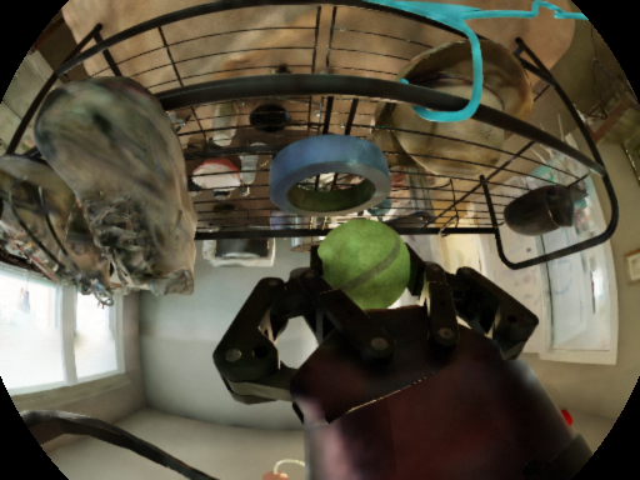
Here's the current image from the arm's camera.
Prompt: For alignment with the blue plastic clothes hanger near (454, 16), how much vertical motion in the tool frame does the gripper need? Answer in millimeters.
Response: 196 up

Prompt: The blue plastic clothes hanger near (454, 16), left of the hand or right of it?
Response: right

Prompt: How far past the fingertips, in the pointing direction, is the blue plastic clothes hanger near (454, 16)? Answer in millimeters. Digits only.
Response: 7

